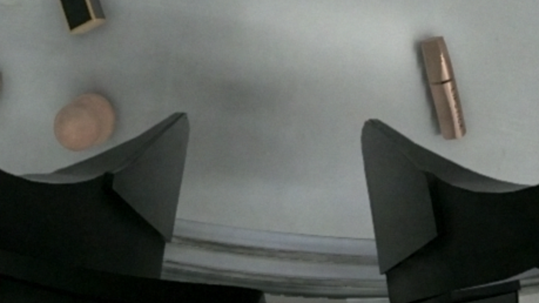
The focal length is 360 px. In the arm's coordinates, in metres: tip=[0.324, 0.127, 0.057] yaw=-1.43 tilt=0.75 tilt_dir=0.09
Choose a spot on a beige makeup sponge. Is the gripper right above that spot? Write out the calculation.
Beige makeup sponge: at (94, 114)
Going straight down, the gripper lands at: (266, 75)
Error right in the image ≈ -0.119 m
Error up in the image ≈ -0.023 m
Image right, in the arm's axes = (cos(yaw), sin(yaw)) = (cos(-1.43), sin(-1.43)) = (0.140, -0.990)
Image up, in the arm's axes = (-sin(yaw), cos(yaw)) = (0.990, 0.140)
Move = error right × image right + error up × image up = -0.119 × (0.140, -0.990) + (-0.023) × (0.990, 0.140) = (-0.039, 0.115) m
Goal = tip + move = (0.324, 0.127) + (-0.039, 0.115) = (0.285, 0.242) m
Distance to move = √((-0.039)² + 0.115²) = 0.121 m
Lined up (within 0.02 m)? 0.121 ≥ 0.02, so no
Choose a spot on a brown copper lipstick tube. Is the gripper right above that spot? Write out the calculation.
Brown copper lipstick tube: at (438, 72)
Going straight down, the gripper lands at: (266, 75)
Error right in the image ≈ 0.127 m
Error up in the image ≈ 0.009 m
Image right, in the arm's axes = (cos(yaw), sin(yaw)) = (cos(-1.43), sin(-1.43)) = (0.140, -0.990)
Image up, in the arm's axes = (-sin(yaw), cos(yaw)) = (0.990, 0.140)
Move = error right × image right + error up × image up = 0.127 × (0.140, -0.990) + 0.009 × (0.990, 0.140) = (0.027, -0.124) m
Goal = tip + move = (0.324, 0.127) + (0.027, -0.124) = (0.351, 0.003) m
Distance to move = √(0.027² + (-0.124)²) = 0.127 m
Lined up (within 0.02 m)? 0.127 ≥ 0.02, so no
